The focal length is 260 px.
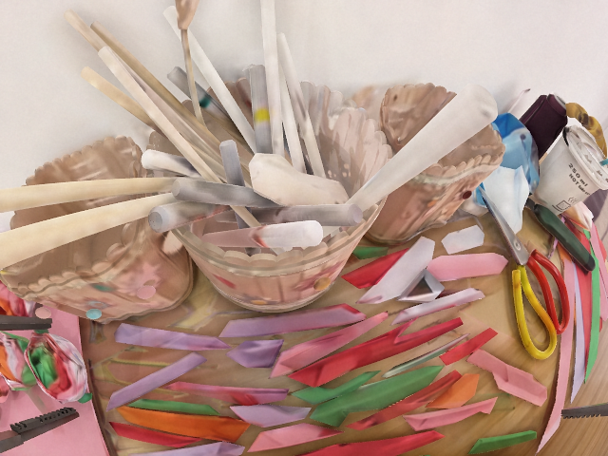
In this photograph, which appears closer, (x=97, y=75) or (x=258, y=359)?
(x=97, y=75)

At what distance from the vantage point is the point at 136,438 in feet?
0.383

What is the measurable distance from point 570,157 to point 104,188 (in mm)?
385

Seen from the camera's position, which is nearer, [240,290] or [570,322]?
[240,290]

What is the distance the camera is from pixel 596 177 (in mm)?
150

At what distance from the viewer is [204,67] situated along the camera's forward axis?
114 mm

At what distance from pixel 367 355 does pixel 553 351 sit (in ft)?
0.701

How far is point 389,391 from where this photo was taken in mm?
152

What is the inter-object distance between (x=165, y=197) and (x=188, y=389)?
0.439 feet

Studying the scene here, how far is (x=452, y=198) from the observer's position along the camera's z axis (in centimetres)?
17.5

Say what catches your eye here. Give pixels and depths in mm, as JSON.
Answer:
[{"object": "white rod", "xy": [464, 106], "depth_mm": 33}, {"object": "white strip", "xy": [378, 292], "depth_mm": 185}, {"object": "wooden stick", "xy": [16, 248], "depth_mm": 27}]

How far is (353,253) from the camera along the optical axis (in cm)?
19.8

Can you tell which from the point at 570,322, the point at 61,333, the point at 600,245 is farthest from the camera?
the point at 600,245

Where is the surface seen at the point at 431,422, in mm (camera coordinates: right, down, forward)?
(94, 143, 141)

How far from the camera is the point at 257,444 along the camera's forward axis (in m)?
0.129

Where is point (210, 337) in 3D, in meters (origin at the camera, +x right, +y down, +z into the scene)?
(-0.063, 0.074, 0.160)

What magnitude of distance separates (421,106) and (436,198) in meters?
0.094

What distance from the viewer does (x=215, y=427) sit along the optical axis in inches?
5.14
